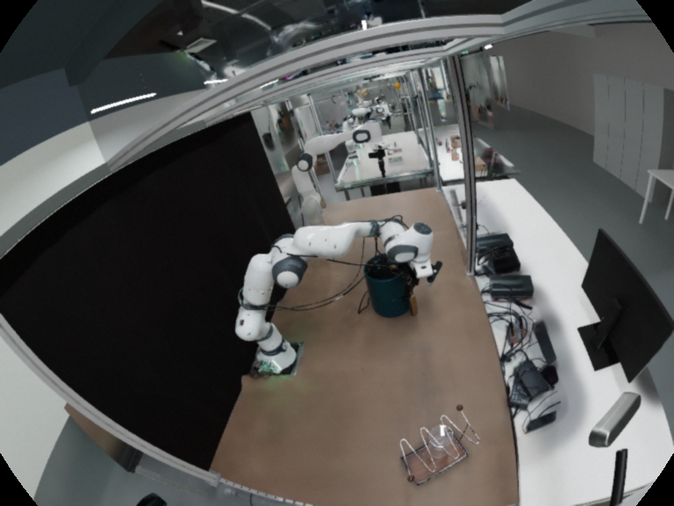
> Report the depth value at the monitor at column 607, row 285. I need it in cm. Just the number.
68
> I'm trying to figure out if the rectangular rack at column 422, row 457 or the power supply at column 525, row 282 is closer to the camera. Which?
rectangular rack
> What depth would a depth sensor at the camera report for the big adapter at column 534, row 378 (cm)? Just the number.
77
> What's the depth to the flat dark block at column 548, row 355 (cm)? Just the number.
83
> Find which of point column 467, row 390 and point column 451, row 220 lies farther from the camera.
point column 451, row 220
